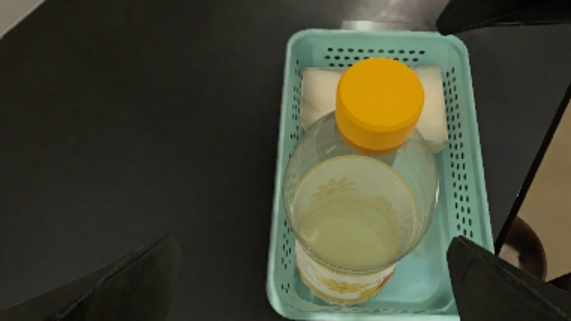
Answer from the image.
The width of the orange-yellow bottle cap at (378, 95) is 31mm.
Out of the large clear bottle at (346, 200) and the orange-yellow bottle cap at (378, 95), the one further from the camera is the large clear bottle.
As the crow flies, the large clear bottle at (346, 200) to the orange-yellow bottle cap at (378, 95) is 55mm.
